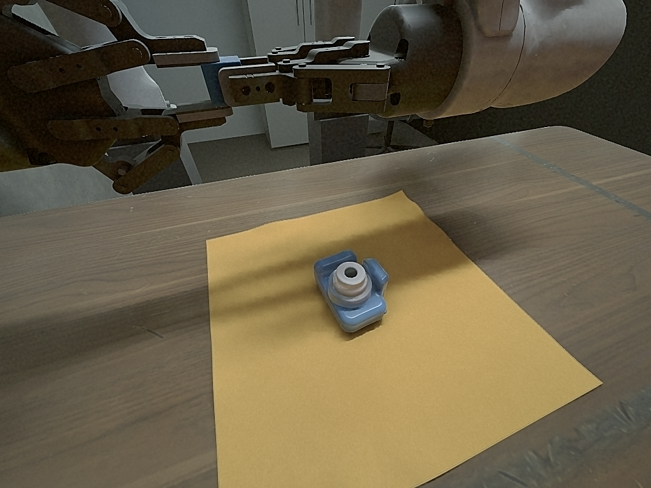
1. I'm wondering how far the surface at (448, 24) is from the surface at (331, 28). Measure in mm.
508
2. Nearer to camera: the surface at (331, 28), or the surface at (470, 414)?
surface at (470, 414)
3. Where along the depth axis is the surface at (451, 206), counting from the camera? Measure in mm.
386
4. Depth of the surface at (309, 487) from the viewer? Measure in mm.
166
